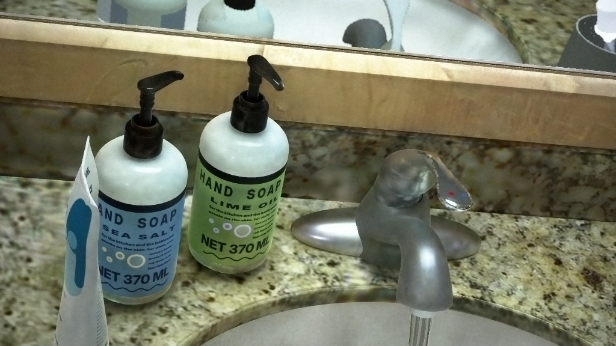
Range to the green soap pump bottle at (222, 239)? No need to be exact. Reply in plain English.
Estimated at 86 cm.

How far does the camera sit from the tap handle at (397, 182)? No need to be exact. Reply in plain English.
Close to 89 cm.

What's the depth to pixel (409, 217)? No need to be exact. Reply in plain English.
I'd estimate 88 cm.

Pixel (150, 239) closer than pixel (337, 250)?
Yes.

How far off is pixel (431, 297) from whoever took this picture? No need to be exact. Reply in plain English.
81 cm, roughly.

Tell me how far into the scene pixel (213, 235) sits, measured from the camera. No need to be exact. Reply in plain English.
The depth is 86 cm.

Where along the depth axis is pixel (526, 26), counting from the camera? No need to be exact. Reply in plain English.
I'd estimate 91 cm.

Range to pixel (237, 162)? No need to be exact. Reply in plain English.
Depth: 82 cm.

